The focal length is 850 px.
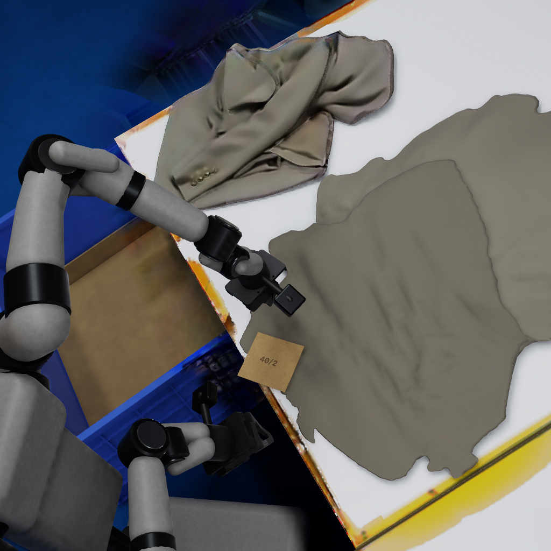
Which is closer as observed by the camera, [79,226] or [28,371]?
[28,371]

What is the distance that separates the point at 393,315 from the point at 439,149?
1.226 feet

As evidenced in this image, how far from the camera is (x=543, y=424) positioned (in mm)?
1424

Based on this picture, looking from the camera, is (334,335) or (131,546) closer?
(131,546)

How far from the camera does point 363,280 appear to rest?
159.1cm

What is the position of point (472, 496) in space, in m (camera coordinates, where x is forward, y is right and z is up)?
(1.392, 0.322, -0.362)

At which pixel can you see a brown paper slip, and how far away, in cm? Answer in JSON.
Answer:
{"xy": [260, 365], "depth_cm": 161.0}

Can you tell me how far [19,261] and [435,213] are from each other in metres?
0.78

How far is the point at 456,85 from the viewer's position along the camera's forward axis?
6.072ft

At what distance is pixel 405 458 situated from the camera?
1437mm

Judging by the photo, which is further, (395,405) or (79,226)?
(79,226)

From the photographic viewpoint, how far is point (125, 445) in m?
1.25

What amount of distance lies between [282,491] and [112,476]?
95.4 cm

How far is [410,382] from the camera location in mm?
1479

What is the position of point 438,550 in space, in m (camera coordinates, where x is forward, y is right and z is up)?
(1.362, 0.261, -0.440)

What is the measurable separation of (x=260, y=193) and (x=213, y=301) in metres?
0.27

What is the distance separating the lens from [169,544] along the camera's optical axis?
115.6 cm

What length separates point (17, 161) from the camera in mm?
3237
